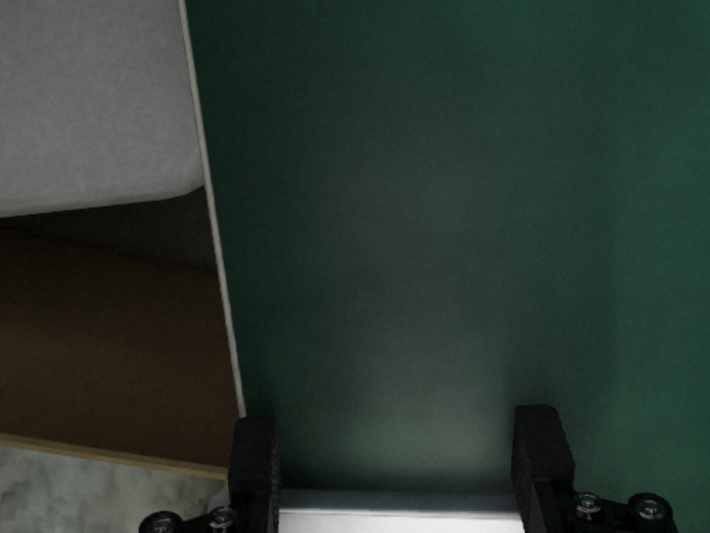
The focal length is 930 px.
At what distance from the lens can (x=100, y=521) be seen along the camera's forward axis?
878 millimetres

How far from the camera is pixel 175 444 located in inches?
23.96

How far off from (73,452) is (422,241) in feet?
1.50

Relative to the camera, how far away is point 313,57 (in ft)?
0.54

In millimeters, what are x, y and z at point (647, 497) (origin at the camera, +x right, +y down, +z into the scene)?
(50, 40, 161)

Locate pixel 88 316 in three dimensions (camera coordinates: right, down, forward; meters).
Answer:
(-0.223, 0.042, 0.780)

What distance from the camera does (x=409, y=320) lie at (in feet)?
0.59

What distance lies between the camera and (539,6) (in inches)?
6.35

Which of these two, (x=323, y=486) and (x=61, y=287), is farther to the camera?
(x=61, y=287)

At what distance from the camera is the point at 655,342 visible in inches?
7.16

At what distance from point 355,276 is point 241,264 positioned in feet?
0.07

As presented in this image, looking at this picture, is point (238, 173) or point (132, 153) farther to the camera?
point (132, 153)

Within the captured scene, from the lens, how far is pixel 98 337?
745mm

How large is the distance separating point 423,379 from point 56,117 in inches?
20.44

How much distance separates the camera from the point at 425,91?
166mm

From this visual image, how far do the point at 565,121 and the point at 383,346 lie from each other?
5.4 cm

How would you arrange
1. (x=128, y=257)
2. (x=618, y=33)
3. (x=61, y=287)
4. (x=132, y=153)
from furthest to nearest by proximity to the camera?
1. (x=128, y=257)
2. (x=61, y=287)
3. (x=132, y=153)
4. (x=618, y=33)

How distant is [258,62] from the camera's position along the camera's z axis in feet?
0.54

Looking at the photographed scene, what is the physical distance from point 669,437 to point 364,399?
0.203ft

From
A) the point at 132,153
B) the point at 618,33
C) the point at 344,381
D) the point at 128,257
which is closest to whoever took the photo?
the point at 618,33

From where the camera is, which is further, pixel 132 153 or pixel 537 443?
pixel 132 153

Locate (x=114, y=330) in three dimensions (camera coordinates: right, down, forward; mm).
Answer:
(-197, 52, 764)

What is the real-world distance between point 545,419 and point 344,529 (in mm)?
45
